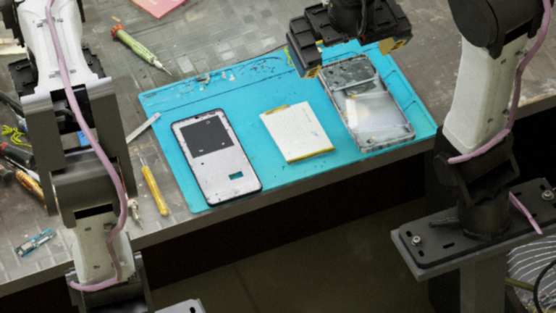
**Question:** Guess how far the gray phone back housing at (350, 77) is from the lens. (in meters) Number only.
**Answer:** 2.33

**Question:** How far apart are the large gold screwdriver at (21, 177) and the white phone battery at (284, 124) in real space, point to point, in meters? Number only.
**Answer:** 0.35

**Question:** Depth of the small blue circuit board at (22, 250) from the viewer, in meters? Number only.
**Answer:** 2.17

